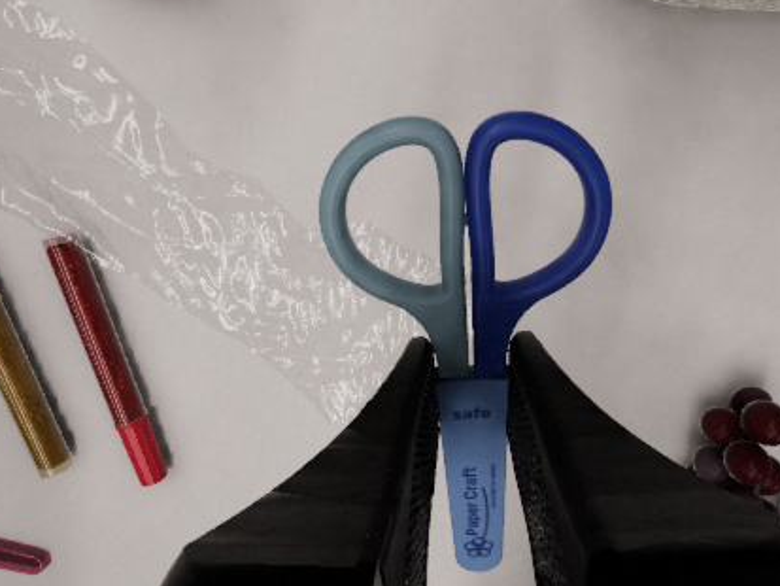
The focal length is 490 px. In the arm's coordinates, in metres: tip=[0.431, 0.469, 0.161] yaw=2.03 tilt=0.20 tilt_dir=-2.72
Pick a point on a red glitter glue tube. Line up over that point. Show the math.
Red glitter glue tube: pixel (82, 312)
Spot straight below the gripper: (461, 257)
Gap right in the image: about -0.180 m
Gap up in the image: about -0.015 m
Image right, in the arm's axes = (cos(yaw), sin(yaw)) = (cos(2.03), sin(2.03)) = (-0.443, 0.896)
Image up, in the arm's axes = (-sin(yaw), cos(yaw)) = (-0.896, -0.443)
Move = gap right * image right + gap up * image up = -0.180 * (-0.443, 0.896) + (-0.015) * (-0.896, -0.443) = (0.093, -0.155) m
New position = tip + move = (0.431, 0.469) + (0.093, -0.155) = (0.524, 0.314) m
Length of the move = sqrt(0.093^2 + (-0.155)^2) = 0.181 m
Lined up before the move (within 0.02 m)? 0.181 >= 0.02, so no
